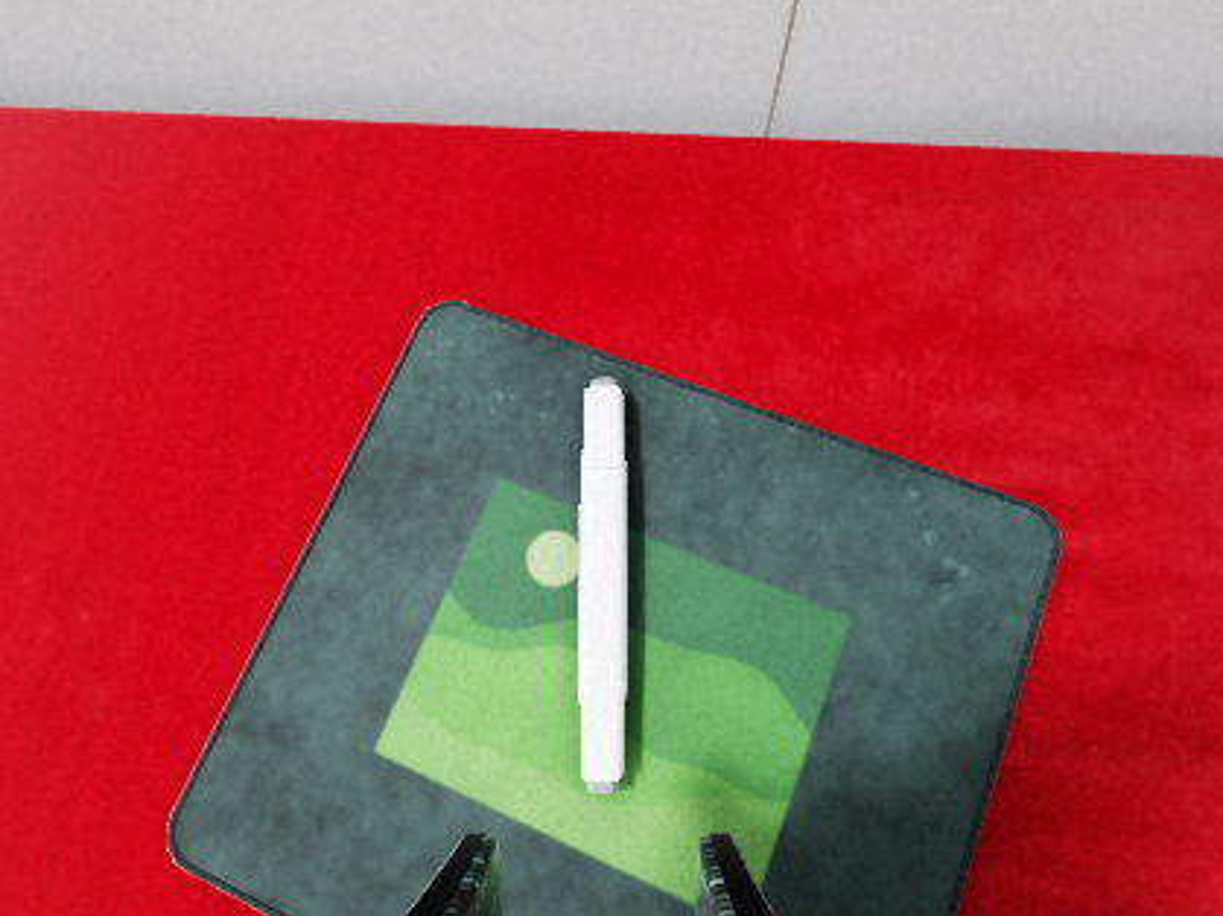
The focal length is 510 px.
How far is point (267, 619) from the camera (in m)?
0.211
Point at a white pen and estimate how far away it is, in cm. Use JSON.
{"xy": [599, 529], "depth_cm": 19.0}
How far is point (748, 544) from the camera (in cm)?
20.2
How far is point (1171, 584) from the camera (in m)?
0.192
